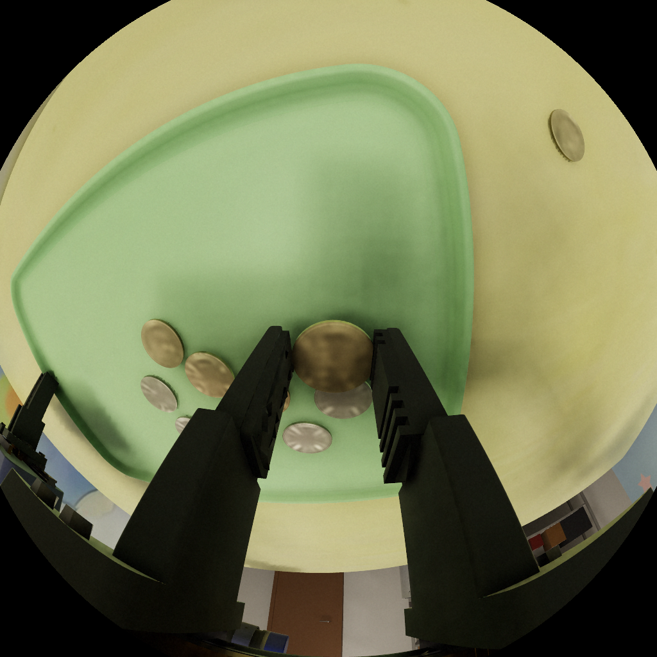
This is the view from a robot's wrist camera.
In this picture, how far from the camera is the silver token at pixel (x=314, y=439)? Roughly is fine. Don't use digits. Eleven centimetres
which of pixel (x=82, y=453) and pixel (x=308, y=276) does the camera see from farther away Pixel (x=82, y=453)
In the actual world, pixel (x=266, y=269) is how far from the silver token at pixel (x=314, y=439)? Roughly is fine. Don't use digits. Eight centimetres
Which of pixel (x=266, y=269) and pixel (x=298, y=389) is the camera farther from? Pixel (x=298, y=389)
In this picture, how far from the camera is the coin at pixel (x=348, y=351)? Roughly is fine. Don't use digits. Seven centimetres
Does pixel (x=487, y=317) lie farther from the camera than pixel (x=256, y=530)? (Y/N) N
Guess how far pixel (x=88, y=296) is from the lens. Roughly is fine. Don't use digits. Eight centimetres
